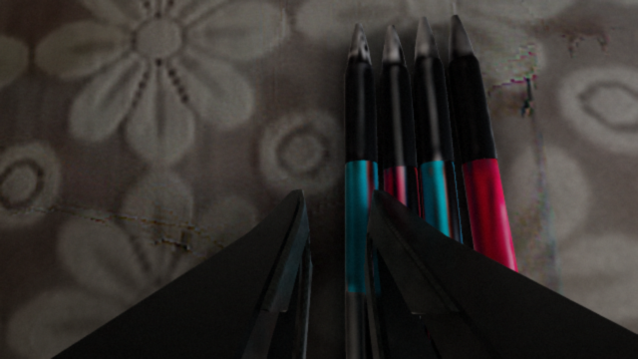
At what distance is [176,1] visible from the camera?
0.461ft

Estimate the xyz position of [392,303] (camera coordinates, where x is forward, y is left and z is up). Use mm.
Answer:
(88, -17, -29)

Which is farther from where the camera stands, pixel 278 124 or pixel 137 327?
pixel 278 124

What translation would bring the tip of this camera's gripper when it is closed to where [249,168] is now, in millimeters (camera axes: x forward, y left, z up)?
(20, 28, 13)

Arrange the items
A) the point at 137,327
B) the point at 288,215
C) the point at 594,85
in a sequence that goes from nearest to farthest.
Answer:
1. the point at 137,327
2. the point at 288,215
3. the point at 594,85

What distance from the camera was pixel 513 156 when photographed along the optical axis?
11.8cm

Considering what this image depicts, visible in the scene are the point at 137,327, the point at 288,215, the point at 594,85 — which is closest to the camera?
the point at 137,327

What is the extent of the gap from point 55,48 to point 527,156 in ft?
0.564

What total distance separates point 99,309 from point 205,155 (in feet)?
0.194

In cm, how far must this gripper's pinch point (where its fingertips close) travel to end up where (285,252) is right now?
4.6

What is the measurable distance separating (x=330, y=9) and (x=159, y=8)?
0.212 feet

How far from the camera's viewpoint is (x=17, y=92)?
137 mm

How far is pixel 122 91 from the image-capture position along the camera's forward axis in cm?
13.4

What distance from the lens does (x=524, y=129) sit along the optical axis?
0.394 feet

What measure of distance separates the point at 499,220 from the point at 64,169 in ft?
0.466

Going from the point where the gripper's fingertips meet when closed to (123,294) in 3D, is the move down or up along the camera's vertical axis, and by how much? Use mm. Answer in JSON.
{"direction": "down", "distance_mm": 28}

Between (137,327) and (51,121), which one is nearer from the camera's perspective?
(137,327)

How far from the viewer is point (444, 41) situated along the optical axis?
0.422 ft

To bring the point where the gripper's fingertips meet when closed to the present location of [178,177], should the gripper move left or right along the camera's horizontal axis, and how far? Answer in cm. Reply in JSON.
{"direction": "left", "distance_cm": 5.2}

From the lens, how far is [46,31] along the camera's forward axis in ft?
0.466

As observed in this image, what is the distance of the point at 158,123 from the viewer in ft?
0.427

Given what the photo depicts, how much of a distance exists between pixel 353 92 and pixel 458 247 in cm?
6.8

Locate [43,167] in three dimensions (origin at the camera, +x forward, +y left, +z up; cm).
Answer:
(13.0, 9.6, 0.4)

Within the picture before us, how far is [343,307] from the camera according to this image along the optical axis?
0.369 feet

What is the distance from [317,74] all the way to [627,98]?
0.330ft

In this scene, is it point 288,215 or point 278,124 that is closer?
point 288,215

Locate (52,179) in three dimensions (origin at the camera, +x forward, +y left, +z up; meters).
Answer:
(0.129, 0.092, 0.000)
